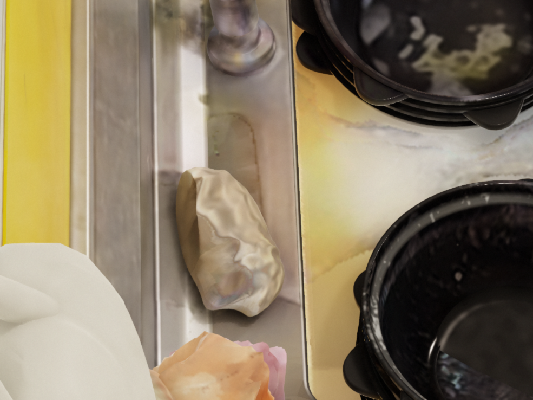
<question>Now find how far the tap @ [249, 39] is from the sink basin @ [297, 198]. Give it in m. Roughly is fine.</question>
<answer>0.1 metres</answer>
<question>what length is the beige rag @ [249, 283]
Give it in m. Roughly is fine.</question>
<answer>0.1 metres</answer>
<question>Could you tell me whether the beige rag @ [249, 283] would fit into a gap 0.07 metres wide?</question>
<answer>yes</answer>
